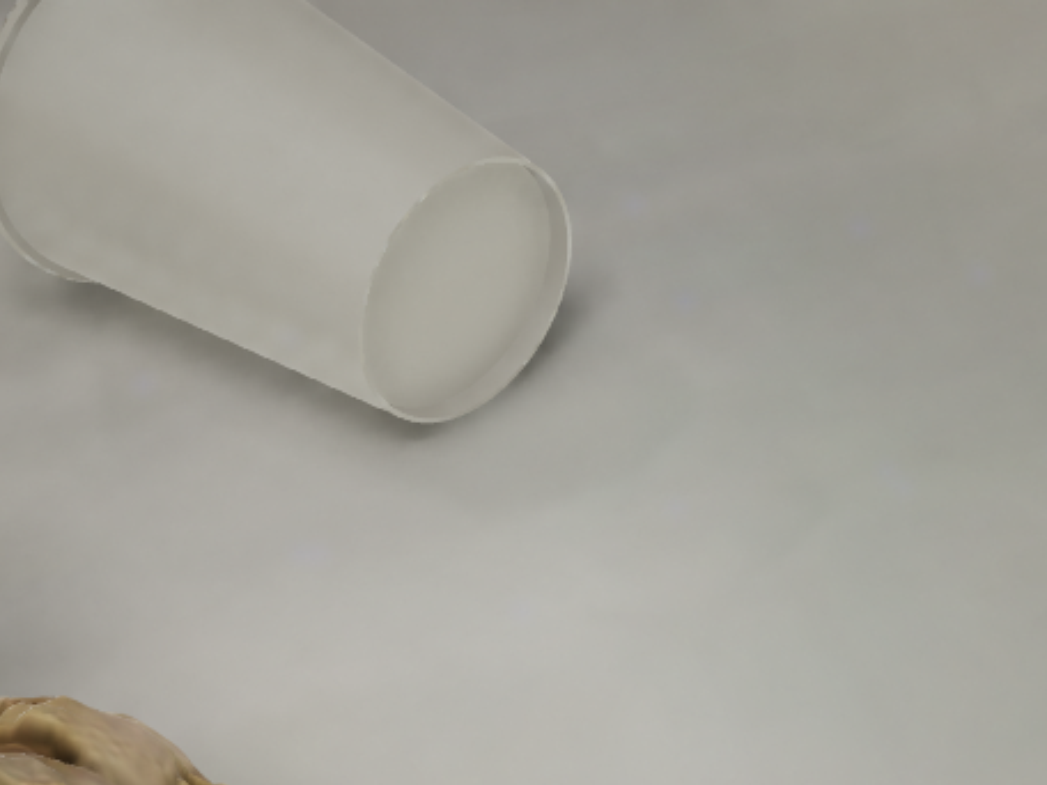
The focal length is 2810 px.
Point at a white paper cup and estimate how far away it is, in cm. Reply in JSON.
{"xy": [292, 196], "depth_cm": 51.9}
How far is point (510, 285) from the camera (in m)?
0.550
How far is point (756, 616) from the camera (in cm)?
49.1
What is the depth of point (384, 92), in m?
0.531
